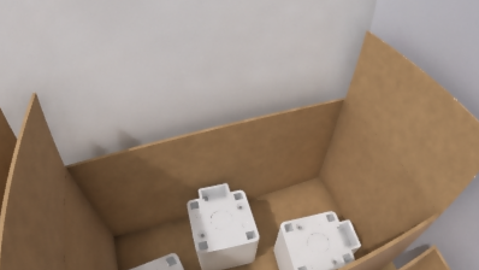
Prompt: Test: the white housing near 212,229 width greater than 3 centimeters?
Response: yes

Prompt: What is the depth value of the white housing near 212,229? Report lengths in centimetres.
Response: 25

